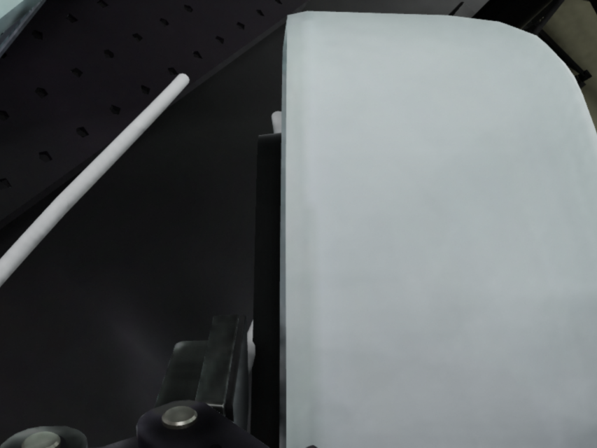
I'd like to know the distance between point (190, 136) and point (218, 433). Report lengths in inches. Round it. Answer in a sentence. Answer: Point (218, 433) lies at a distance from point (190, 136) of about 12 in.
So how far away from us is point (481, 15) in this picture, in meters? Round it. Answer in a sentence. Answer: The distance from the camera to point (481, 15) is 0.59 m.
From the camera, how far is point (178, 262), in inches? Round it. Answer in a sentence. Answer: From the lens, point (178, 262) is about 14 in away.
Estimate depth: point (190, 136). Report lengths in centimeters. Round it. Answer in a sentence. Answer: Point (190, 136) has a depth from the camera of 41 cm.
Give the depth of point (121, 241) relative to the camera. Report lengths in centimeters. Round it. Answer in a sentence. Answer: Point (121, 241) sits 35 cm from the camera.
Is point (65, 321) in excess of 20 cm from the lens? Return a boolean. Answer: true
